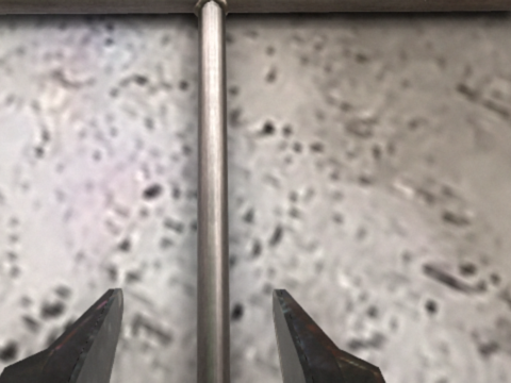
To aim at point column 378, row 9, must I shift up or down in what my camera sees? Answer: up
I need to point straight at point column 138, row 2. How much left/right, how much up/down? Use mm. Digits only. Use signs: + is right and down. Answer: (-19, -65)
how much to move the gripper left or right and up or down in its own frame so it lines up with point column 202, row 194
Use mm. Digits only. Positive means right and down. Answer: (+1, -16)
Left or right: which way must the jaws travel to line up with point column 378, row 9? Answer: right
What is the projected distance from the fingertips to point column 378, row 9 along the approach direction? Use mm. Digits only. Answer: 66
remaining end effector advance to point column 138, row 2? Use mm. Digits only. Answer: 64
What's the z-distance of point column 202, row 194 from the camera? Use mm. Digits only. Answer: 128
